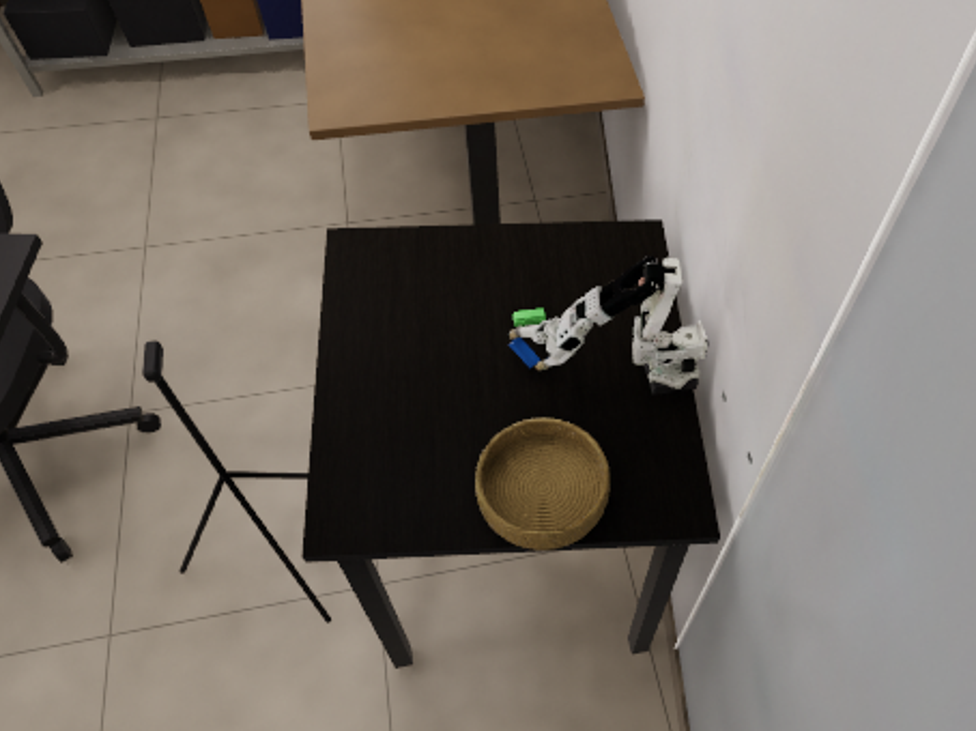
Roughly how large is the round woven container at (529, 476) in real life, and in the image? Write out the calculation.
Physical size ≈ 20.5 cm
Edges: (475, 483), (610, 483)
Apparent size = 610 − 475 = 135 px
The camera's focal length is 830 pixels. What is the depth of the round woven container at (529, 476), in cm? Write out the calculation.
Depth = focal length × physical size ÷ apparent size = 830 × 20.5 ÷ 135 = 126.0 cm
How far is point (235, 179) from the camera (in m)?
2.709
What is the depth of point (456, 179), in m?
2.764
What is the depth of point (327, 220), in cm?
263.2
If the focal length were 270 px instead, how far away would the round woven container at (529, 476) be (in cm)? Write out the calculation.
Depth = focal length × physical size ÷ apparent size = 270 × 20.5 ÷ 135 = 41.0 cm
